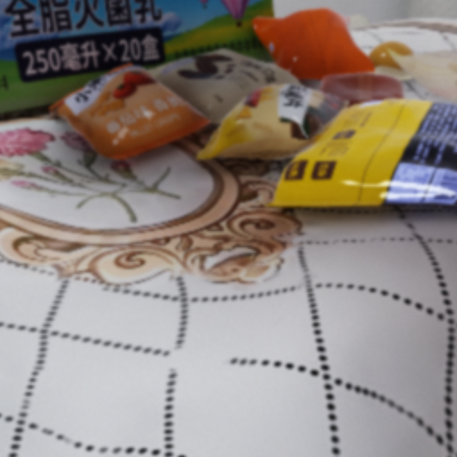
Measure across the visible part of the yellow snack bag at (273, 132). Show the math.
Real size ≈ 4.9 cm
Endpoints: (273, 84), (273, 159)
Size in pixels = 159 - 84 = 75 px
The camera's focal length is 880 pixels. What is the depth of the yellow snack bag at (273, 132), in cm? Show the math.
Depth = focal length × real size / size in pixels = 880 × 4.9 / 75 = 57.5 cm
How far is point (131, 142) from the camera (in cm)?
56.9
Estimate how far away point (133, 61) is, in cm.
66.1
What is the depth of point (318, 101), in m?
0.556
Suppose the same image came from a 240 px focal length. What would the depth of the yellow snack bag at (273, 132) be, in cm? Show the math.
Depth = focal length × real size / size in pixels = 240 × 4.9 / 75 = 15.7 cm
